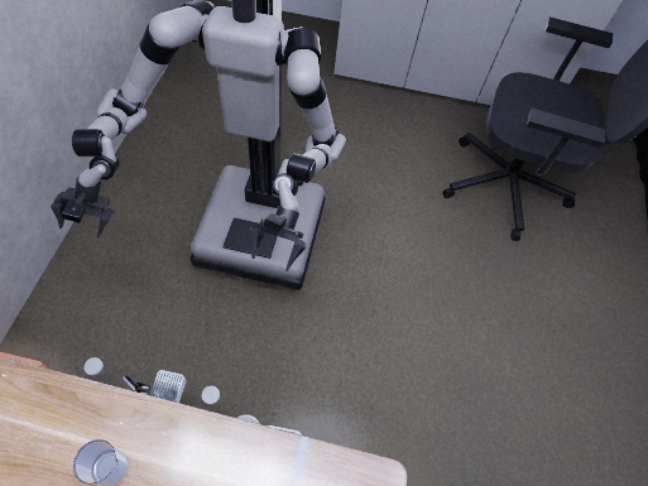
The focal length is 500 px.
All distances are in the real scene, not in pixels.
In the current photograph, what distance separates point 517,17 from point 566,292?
4.168 feet

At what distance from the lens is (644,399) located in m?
2.003

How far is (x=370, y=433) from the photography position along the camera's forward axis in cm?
184.9

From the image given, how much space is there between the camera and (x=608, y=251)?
92.79 inches

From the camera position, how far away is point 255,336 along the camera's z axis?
79.02 inches

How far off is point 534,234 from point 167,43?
6.108 ft

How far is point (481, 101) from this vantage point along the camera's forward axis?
2.738m

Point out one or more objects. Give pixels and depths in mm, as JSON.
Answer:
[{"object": "transparent measuring cup", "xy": [114, 462], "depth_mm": 948}]

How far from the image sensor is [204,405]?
72.87 inches

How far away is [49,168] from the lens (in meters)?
1.966

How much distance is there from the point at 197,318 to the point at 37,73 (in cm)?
109.6

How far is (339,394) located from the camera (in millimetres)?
1914

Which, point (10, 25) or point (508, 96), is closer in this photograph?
point (10, 25)

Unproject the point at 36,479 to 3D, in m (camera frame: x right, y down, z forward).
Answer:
(-0.547, 0.449, 0.924)

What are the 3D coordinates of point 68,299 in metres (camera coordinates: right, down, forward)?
(-1.059, 0.236, 2.023)

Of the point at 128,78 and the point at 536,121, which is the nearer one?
the point at 128,78

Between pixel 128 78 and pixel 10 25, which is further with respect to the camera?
pixel 10 25

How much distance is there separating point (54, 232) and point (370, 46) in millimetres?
1776
